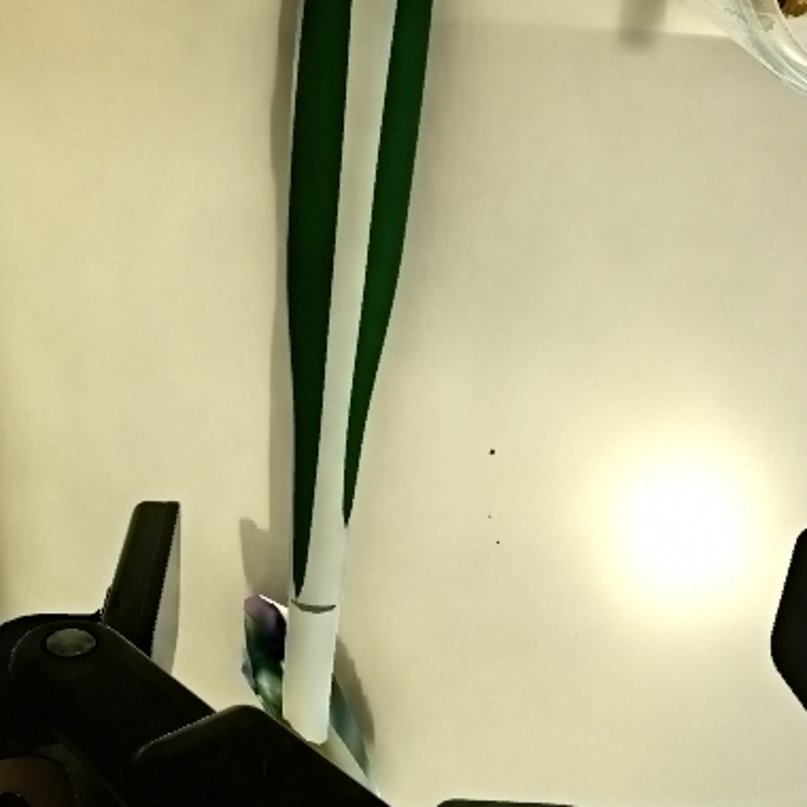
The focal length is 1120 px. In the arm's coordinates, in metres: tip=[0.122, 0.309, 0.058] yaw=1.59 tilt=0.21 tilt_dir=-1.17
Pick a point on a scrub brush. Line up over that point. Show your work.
Scrub brush: at (355, 168)
Spot straight below the gripper: (491, 313)
Offset right in the picture ≈ -0.030 m
Offset up in the picture ≈ 0.038 m
Picture right, in the arm's axes = (cos(yaw), sin(yaw)) = (cos(1.59), sin(1.59)) = (-0.019, 1.000)
Picture up, in the arm's axes = (-sin(yaw), cos(yaw)) = (-1.000, -0.019)
Move = offset right × picture right + offset up × picture up = -0.030 × (-0.019, 1.000) + 0.038 × (-1.000, -0.019) = (-0.037, -0.031) m
Goal = tip + move = (0.122, 0.309) + (-0.037, -0.031) = (0.085, 0.278) m
Distance to move = √((-0.037)² + (-0.031)²) = 0.048 m
Lined up to begin with (within 0.02 m)? 0.048 ≥ 0.02, so no
